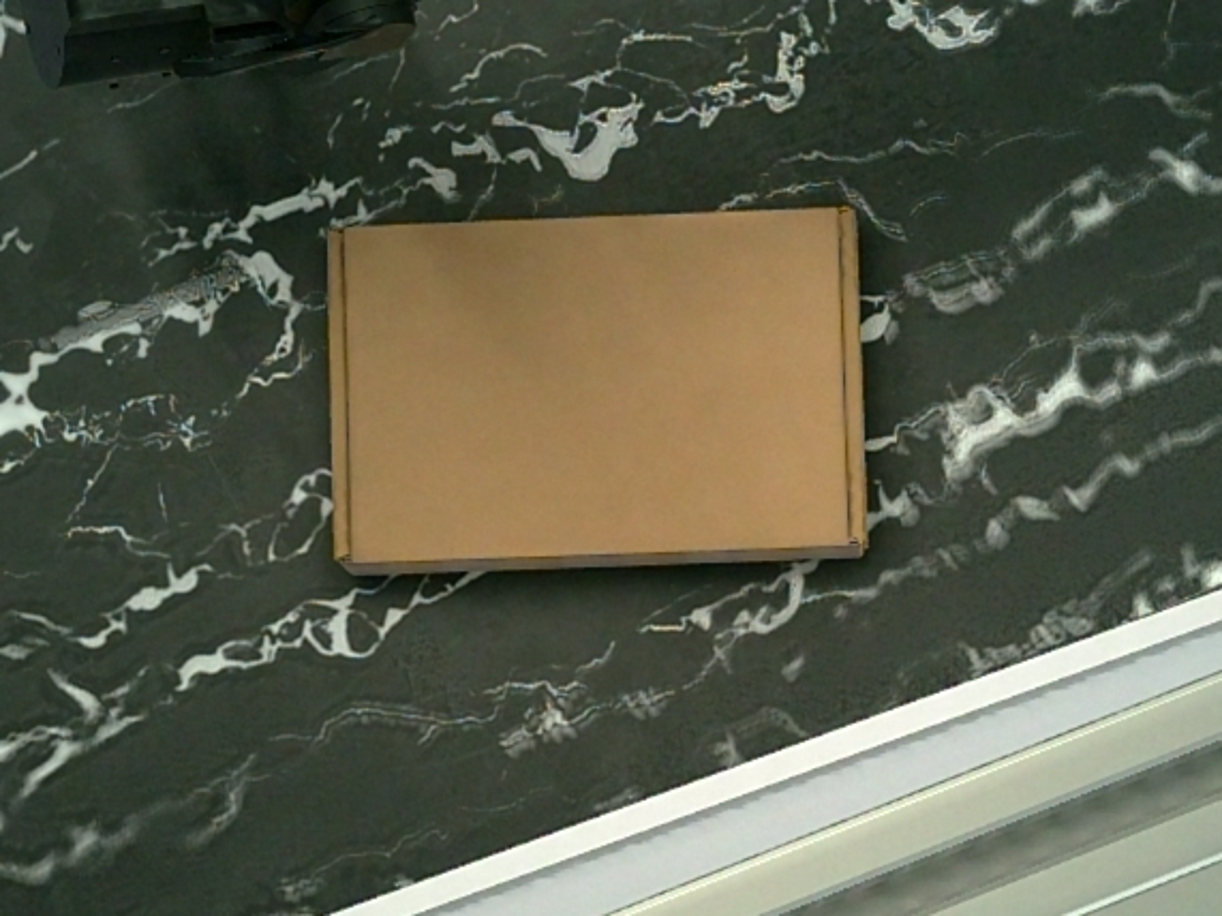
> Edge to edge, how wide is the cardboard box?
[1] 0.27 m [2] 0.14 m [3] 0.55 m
[2] 0.14 m
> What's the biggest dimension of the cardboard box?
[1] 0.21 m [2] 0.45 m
[1] 0.21 m
